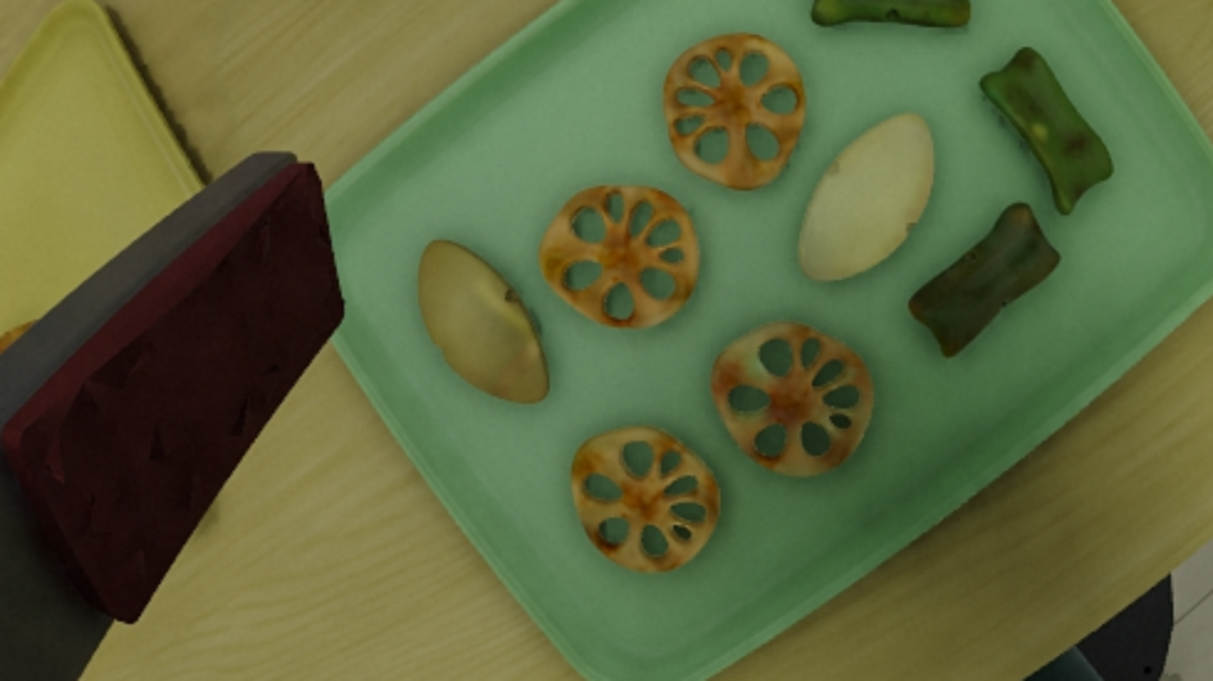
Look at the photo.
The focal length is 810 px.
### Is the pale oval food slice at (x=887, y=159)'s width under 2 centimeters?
no

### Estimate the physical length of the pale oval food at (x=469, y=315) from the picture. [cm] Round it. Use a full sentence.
Taking its longest dimension, the pale oval food at (x=469, y=315) measures about 7 centimeters.

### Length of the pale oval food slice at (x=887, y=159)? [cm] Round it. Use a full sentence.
Measured end to end, the pale oval food slice at (x=887, y=159) is approximately 7 centimeters.

